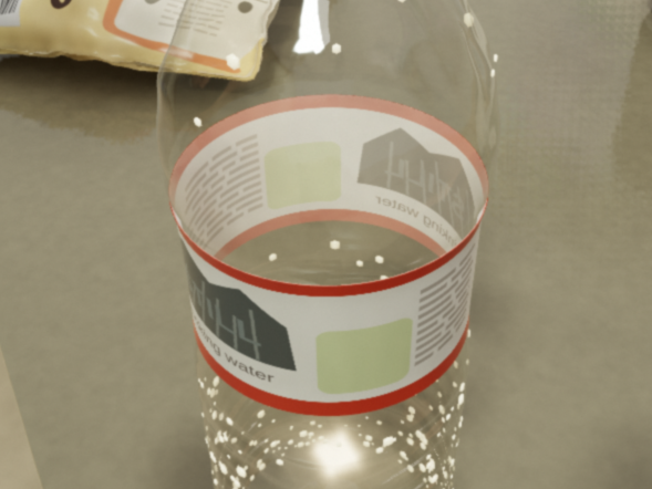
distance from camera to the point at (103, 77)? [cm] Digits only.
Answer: 47
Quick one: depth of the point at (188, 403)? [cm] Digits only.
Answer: 30
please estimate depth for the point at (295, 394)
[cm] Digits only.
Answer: 17
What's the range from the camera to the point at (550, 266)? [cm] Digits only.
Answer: 35
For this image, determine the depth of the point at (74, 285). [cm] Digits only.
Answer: 35
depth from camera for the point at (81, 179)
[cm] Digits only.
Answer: 40
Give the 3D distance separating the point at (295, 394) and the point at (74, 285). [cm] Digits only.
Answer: 20
